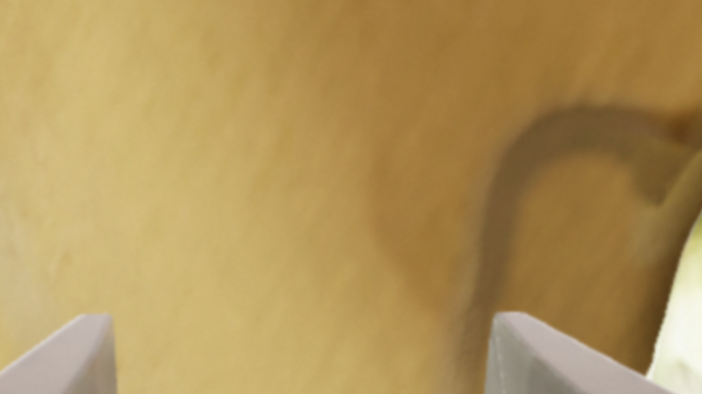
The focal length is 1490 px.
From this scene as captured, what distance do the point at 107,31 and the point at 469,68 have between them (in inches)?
1.70

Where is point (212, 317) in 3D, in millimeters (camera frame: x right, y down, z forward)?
(-18, 16, 194)

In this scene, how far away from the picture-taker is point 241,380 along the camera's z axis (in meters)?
0.198

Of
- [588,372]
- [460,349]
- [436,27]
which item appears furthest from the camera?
[460,349]

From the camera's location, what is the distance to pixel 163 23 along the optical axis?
175mm

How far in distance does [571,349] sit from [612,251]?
8.1 cm

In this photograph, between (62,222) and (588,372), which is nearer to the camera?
(588,372)

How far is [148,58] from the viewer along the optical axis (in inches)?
6.95

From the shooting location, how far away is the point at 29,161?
0.595 ft

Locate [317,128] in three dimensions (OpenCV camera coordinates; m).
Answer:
(-0.004, -0.008, 0.182)

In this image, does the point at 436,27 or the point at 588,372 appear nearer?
the point at 588,372

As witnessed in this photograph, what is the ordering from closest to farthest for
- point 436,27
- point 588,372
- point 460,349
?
point 588,372
point 436,27
point 460,349

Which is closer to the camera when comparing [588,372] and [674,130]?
[588,372]

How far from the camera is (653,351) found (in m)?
0.201

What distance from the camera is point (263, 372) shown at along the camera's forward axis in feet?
0.650

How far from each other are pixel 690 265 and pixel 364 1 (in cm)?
5.2

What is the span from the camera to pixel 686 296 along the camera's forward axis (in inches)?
7.33

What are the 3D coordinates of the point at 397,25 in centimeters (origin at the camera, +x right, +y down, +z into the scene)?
(0.5, -2.0, 17.7)

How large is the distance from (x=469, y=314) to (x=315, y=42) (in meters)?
0.043

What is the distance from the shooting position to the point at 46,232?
0.186m

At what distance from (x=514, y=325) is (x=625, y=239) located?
0.072 m

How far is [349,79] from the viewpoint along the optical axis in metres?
0.180
